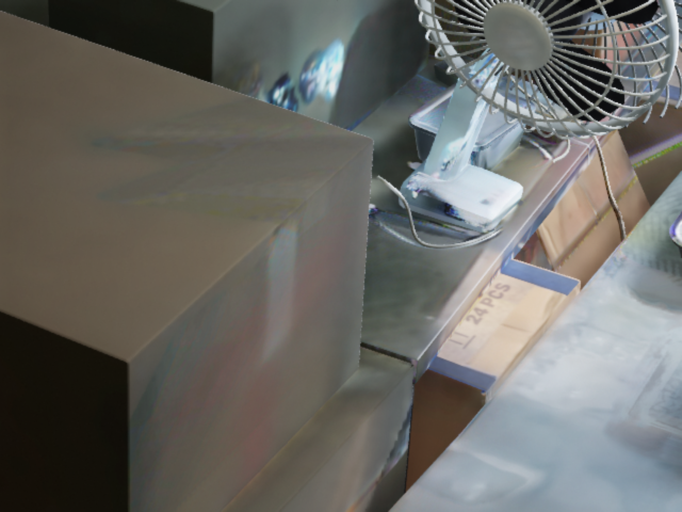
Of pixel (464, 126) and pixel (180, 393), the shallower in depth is pixel (180, 393).
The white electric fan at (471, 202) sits 8.4ft from the camera.
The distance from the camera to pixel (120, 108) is 7.3ft.
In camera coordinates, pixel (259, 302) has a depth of 6.9ft.
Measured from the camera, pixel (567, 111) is 7.9ft away.
